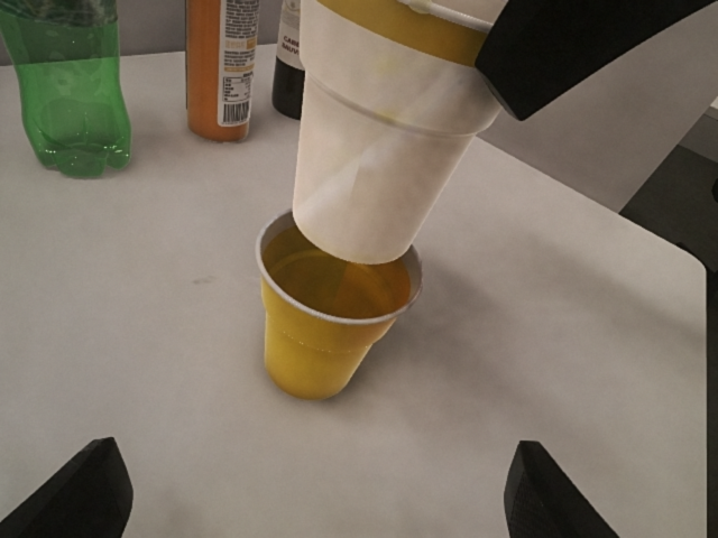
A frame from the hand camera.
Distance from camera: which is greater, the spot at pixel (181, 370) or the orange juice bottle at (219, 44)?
orange juice bottle at (219, 44)
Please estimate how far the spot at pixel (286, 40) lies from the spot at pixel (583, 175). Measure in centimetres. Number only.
36.9
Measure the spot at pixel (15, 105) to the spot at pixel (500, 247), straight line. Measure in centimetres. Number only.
41.0
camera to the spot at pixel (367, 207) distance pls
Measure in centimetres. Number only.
12.5
